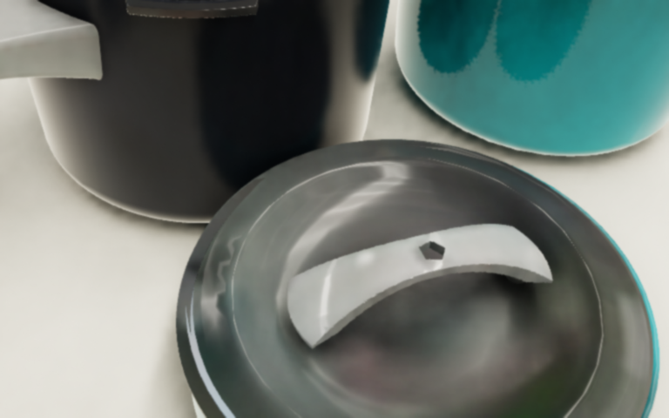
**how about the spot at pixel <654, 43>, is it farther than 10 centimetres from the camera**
yes

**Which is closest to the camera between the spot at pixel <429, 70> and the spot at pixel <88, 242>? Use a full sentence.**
Between the spot at pixel <429, 70> and the spot at pixel <88, 242>, the one that comes first in depth is the spot at pixel <88, 242>.

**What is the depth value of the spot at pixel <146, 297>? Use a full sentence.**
In this image, the depth of the spot at pixel <146, 297> is roughly 21.7 centimetres.

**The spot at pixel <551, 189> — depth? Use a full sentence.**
The depth of the spot at pixel <551, 189> is 21.3 centimetres.

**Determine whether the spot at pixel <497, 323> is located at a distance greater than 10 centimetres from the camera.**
yes

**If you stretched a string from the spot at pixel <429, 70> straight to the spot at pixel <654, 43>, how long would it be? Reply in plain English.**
Straight-line distance, the spot at pixel <429, 70> to the spot at pixel <654, 43>: 7.2 centimetres.

